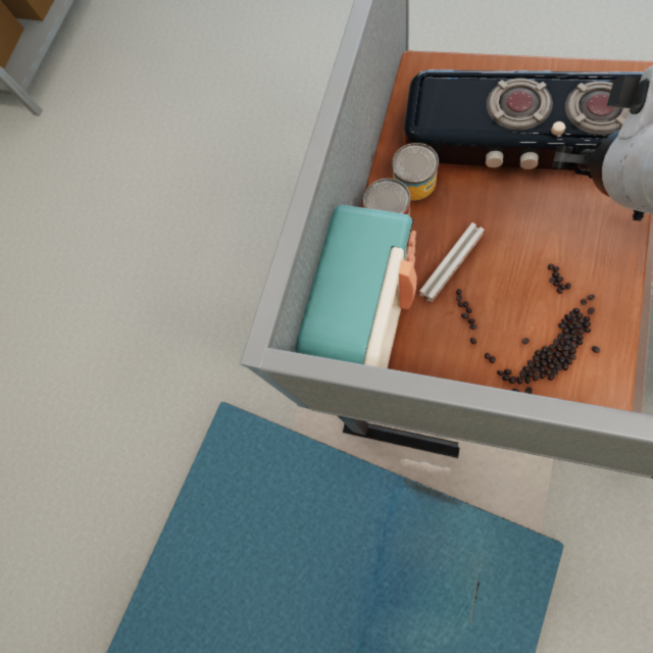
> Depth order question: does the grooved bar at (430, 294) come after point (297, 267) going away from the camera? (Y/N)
Y
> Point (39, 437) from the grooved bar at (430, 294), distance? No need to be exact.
1.4 meters
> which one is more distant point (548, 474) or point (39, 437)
point (39, 437)
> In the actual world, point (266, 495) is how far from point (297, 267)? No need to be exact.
1.0 meters
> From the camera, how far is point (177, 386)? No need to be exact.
1.5 meters
